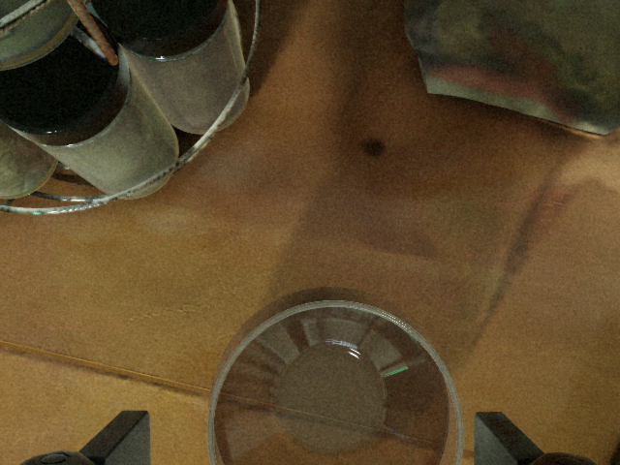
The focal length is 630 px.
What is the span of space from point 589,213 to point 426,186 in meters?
0.08

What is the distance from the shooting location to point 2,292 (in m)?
0.29

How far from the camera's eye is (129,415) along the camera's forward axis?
16.2cm

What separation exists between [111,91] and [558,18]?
0.534 feet

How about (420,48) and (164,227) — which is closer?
(420,48)

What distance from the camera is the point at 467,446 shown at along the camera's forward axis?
27.7cm

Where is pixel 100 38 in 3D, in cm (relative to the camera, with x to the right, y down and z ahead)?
(-4.8, -4.5, 14.6)

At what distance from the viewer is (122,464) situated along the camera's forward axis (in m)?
0.14

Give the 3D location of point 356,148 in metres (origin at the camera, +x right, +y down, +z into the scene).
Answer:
(0.022, -0.040, 0.303)

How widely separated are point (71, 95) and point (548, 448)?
9.39 inches

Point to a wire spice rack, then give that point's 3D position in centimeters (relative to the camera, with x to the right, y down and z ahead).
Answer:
(206, 137), at (-4.2, -3.9, 25.7)

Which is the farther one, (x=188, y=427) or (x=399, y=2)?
(x=399, y=2)

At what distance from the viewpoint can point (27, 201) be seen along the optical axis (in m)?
0.30

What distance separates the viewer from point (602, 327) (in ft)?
0.94

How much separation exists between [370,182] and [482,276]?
0.07 meters

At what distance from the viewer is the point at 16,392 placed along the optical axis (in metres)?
0.28

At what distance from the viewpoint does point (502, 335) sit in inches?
11.24

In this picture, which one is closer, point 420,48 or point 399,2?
point 420,48
